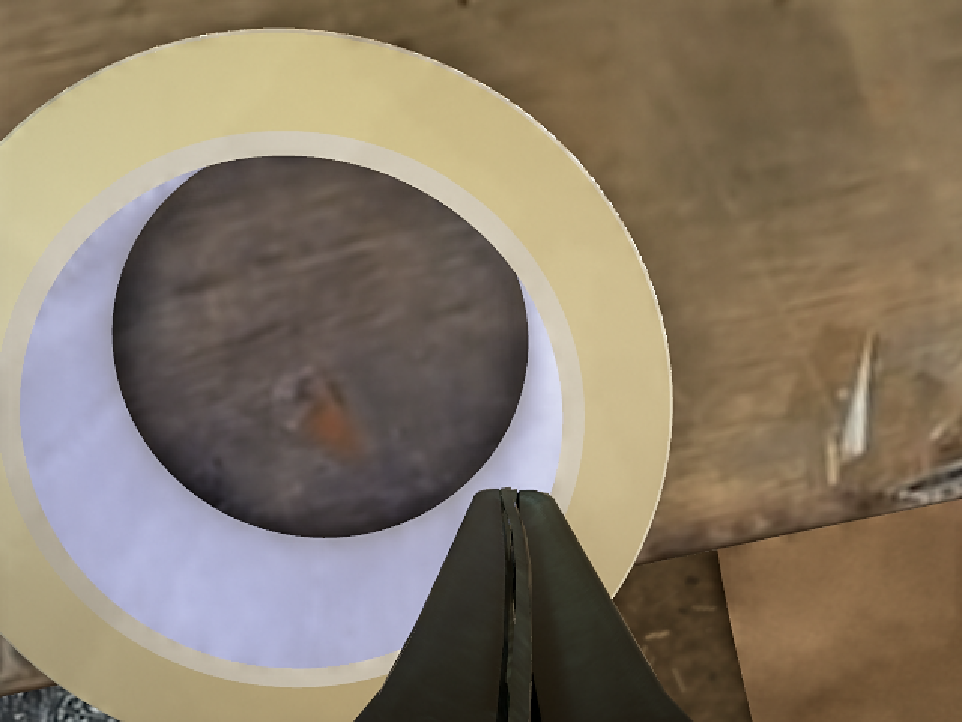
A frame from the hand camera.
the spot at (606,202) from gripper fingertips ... 64 mm
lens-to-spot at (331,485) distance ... 206 mm
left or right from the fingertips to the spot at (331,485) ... left
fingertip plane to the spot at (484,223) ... 60 mm
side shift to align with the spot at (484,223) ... 1 mm left
